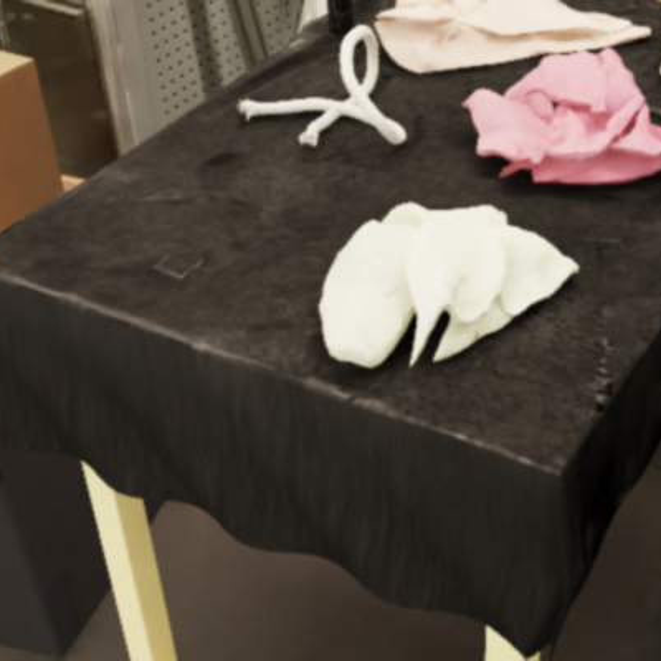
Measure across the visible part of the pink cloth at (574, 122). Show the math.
Physical span ≈ 17.2 cm
Edge pixels: (479, 153), (644, 100)
Span in pixels = √((644 - 479)² + (153 - 100)²) = 173 px
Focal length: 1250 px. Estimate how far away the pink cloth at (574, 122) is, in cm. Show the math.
Depth = focal length × physical span / span in pixels = 1250 × 17.2 / 173 = 124.3 cm
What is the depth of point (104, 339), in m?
1.092
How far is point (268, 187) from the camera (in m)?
1.252
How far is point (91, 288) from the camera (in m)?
1.110
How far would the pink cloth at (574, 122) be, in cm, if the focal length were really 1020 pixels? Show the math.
Depth = focal length × physical span / span in pixels = 1020 × 17.2 / 173 = 101.4 cm
